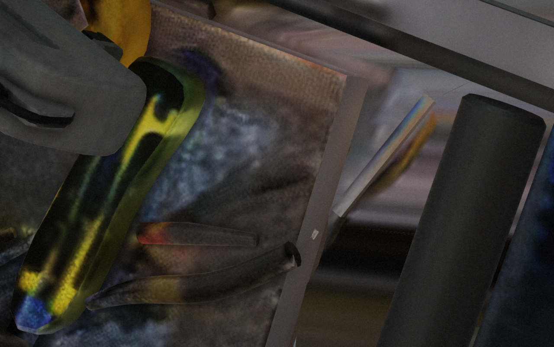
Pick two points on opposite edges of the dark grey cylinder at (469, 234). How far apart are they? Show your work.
Actual size ≈ 3.5 cm
Edges: (420, 217), (504, 246)
Size in the image = √((504 - 420)² + (246 - 217)²) = 89 px
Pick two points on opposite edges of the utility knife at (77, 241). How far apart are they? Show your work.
Actual size ≈ 15.7 cm
Edges: (22, 339), (179, 63)
Size in the image = √((179 - 22)² + (339 - 63)²) = 318 px
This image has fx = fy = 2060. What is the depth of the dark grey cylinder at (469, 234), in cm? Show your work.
Depth = focal length · actual size / size in the image = 2060 · 3.5 / 89 = 81.0 cm
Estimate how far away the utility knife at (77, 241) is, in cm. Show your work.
Depth = focal length · actual size / size in the image = 2060 · 15.7 / 318 = 101.7 cm
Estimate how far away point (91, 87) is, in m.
0.851
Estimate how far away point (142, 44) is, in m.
0.974
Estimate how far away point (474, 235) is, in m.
0.796
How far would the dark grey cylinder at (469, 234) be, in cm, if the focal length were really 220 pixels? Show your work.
Depth = focal length · actual size / size in the image = 220 · 3.5 / 89 = 8.7 cm
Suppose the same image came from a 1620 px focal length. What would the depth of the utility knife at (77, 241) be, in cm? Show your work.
Depth = focal length · actual size / size in the image = 1620 · 15.7 / 318 = 80.0 cm
